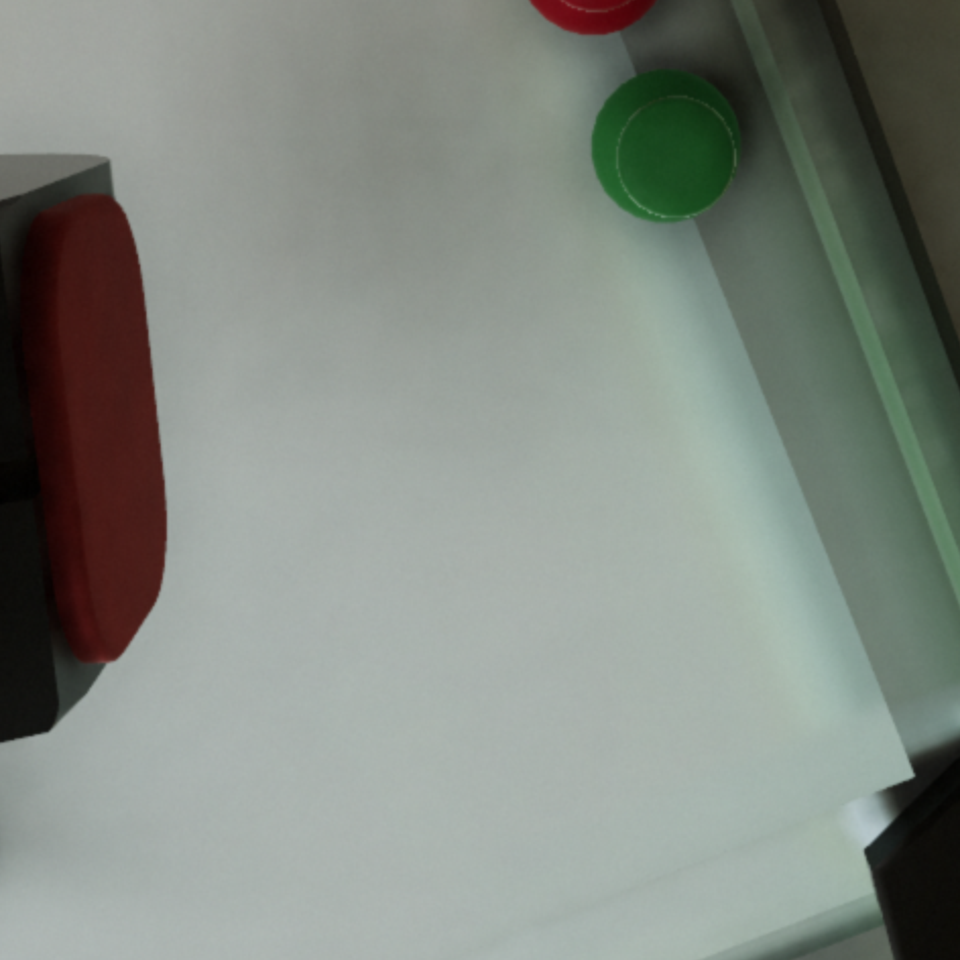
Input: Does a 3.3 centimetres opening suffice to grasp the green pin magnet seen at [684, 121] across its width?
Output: yes
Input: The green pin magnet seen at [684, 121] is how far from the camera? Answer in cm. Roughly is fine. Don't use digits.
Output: eighteen centimetres
